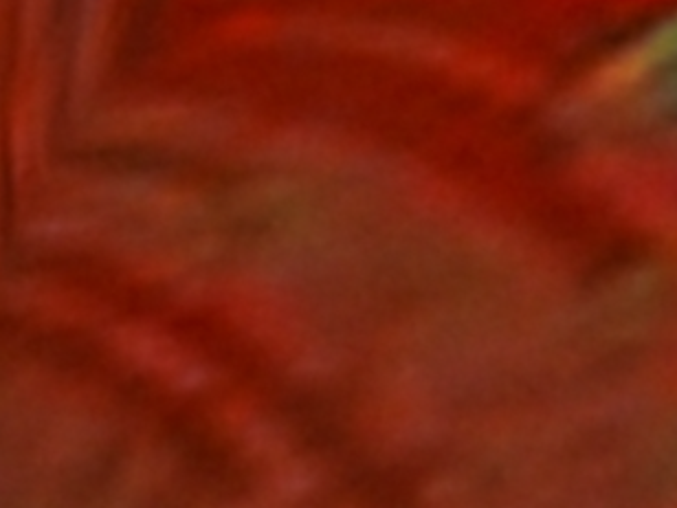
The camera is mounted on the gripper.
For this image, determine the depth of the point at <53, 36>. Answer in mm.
120
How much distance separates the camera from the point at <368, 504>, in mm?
114
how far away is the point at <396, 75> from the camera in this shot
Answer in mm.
127
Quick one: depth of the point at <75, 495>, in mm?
117
